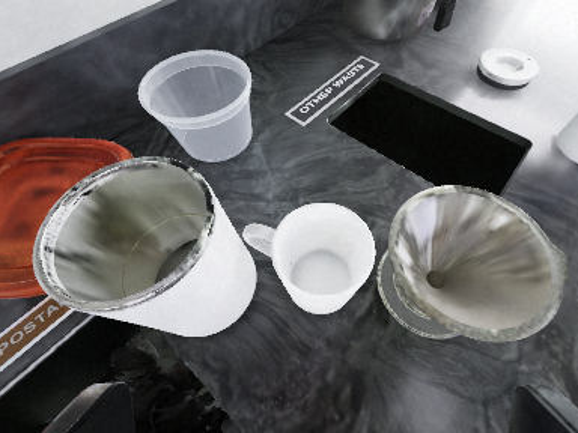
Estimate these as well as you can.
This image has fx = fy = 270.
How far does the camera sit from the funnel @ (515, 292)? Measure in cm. 17.3 cm or so.
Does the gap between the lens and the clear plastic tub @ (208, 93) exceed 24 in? No.
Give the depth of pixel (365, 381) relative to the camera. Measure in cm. The camera is 21.4 cm from pixel (365, 381).
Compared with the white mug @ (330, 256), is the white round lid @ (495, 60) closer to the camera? No.
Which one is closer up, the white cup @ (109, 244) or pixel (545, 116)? The white cup @ (109, 244), it seems.
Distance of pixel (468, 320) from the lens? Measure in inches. I'd say 6.3 in.
